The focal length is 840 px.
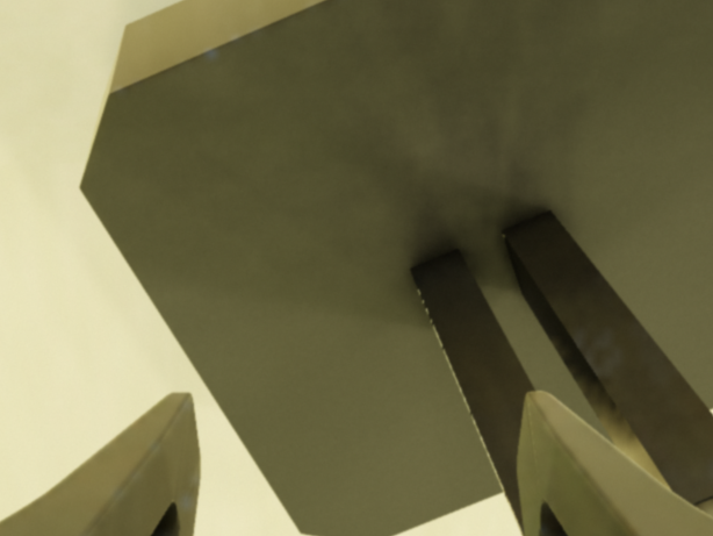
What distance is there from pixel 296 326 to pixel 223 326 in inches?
2.76

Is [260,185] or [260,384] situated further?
[260,384]

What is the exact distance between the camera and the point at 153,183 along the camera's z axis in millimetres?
714

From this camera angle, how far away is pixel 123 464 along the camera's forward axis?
0.286 ft

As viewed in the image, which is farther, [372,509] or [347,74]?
[372,509]

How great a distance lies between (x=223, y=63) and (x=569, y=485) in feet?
2.049

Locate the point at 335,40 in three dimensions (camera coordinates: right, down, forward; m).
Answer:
(-0.017, -0.183, 0.678)

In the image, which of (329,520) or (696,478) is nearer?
(696,478)

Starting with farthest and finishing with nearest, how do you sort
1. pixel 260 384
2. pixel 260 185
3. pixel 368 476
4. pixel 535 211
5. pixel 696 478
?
1. pixel 368 476
2. pixel 260 384
3. pixel 535 211
4. pixel 260 185
5. pixel 696 478

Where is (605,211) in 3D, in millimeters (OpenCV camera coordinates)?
(239, -54, 805)

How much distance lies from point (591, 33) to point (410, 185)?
0.656 ft

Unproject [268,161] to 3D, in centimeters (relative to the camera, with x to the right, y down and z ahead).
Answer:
(-7.5, -9.2, 72.1)

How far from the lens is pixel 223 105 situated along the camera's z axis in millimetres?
690

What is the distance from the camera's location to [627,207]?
0.807m

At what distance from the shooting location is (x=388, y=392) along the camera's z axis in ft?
2.875

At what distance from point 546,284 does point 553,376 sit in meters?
0.224

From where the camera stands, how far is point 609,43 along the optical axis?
2.356ft

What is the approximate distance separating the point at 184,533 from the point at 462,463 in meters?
0.873

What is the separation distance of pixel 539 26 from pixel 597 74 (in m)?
0.073

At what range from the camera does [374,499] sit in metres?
0.954

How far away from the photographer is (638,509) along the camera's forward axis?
7.6 centimetres

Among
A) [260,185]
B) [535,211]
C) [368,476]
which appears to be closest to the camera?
[260,185]

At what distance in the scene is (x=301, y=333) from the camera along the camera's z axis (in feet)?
2.688
